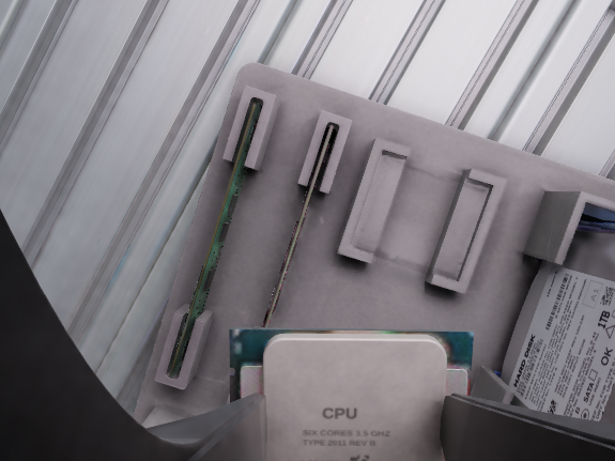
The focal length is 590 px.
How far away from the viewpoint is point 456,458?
0.371ft

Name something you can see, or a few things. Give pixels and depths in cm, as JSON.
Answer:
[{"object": "green ram", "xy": [203, 279], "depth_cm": 27.5}]

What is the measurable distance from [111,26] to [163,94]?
4.2 cm

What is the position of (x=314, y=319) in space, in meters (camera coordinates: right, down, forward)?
(0.004, 0.045, 0.302)

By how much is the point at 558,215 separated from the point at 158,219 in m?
0.19

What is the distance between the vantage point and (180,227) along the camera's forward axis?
12.07 inches

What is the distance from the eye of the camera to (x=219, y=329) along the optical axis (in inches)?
11.91

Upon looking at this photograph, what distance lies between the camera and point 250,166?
0.893 ft

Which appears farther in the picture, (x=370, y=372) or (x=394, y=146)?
(x=394, y=146)

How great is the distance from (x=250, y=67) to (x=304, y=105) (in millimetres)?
32

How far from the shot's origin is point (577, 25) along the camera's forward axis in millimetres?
297

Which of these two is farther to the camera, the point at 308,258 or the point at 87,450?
the point at 308,258

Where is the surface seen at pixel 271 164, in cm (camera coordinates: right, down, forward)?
(-1.8, -3.3, 29.7)

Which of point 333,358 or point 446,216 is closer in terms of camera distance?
point 333,358

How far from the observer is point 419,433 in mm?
126

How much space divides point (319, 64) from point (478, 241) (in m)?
0.12

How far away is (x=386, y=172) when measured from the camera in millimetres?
287

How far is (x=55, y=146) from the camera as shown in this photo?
0.30 metres
